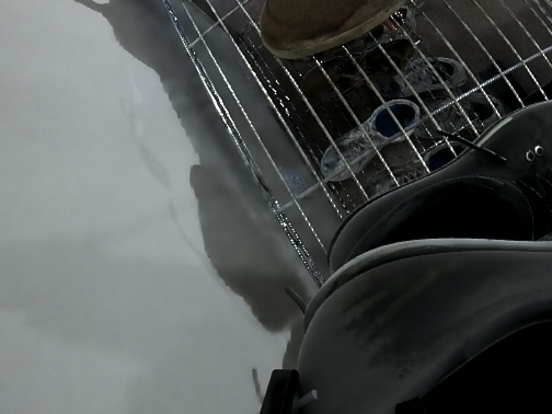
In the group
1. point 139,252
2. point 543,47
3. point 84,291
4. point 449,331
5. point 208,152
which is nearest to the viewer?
point 449,331

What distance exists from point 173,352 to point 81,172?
13.0 centimetres

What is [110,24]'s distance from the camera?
31.4 centimetres

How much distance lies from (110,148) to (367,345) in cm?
22.9

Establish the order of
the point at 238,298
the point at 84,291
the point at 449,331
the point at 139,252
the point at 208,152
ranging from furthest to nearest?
1. the point at 208,152
2. the point at 238,298
3. the point at 139,252
4. the point at 84,291
5. the point at 449,331

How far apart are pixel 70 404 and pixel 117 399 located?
0.026m

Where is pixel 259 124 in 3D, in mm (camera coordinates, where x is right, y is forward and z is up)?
(-40, 656, 180)

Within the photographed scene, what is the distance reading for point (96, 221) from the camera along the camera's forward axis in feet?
0.567

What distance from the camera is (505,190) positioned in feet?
0.467

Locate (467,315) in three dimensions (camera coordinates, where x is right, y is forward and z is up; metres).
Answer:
(0.055, 0.073, -0.032)

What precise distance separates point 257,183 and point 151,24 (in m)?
0.376

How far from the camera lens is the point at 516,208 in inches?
5.30

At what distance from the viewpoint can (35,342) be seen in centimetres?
9.9

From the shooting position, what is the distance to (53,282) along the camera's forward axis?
4.94 inches

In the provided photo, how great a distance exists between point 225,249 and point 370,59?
58.4 centimetres

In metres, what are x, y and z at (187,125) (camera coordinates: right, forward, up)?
(-0.110, 0.360, 0.099)

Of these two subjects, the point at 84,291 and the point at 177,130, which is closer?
the point at 84,291

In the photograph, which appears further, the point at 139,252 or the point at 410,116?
the point at 410,116

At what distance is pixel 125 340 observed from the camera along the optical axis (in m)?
0.142

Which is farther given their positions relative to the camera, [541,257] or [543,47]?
[543,47]

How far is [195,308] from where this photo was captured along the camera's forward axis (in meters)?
0.202

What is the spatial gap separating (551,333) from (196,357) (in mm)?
196

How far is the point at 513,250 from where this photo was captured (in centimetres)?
9.8
